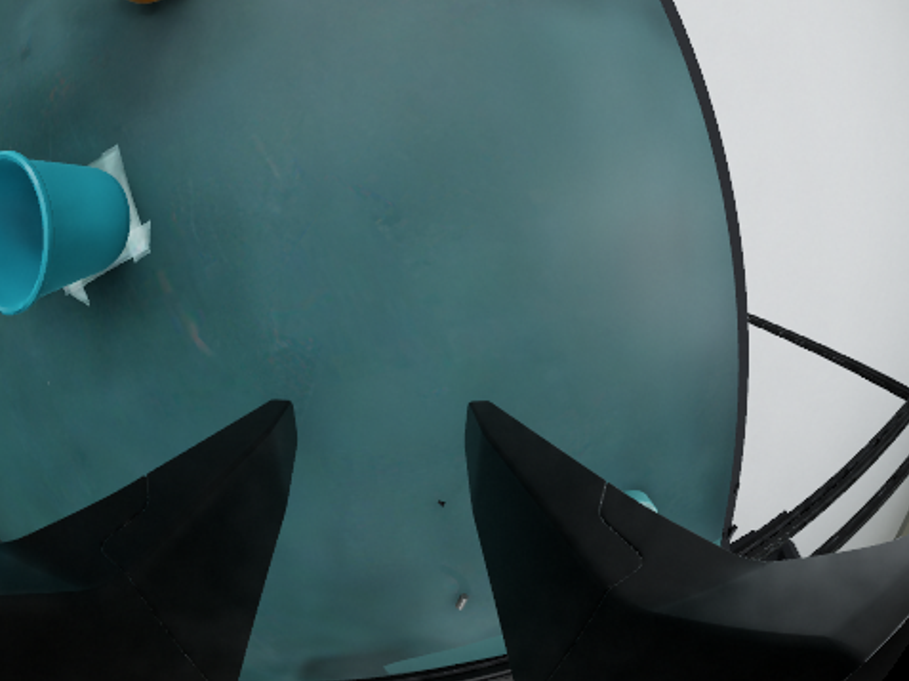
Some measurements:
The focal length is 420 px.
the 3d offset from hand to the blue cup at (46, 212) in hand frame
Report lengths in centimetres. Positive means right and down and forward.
(-12.6, -4.4, 5.1)
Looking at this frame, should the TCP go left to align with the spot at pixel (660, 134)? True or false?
false
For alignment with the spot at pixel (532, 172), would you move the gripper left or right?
right
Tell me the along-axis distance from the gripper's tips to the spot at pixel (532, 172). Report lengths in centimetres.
12.1
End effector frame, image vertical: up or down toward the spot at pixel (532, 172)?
up
